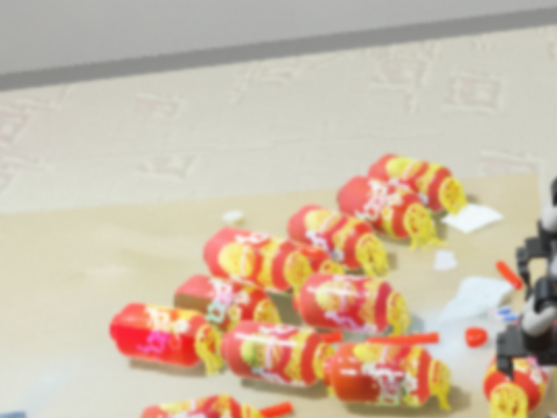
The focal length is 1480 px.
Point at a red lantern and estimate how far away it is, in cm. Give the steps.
Location: (186, 342)
Edges: (161, 363), (174, 308)
Span in the image = sqrt((174 - 161)^2 + (363 - 308)^2) = 57 px
Physical span: about 10.7 cm
Depth = focal length * physical span / span in the image = 1480 * 10.7 / 57 = 277.8 cm
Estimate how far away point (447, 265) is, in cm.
303.4
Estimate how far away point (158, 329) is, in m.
2.784
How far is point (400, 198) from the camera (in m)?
3.087
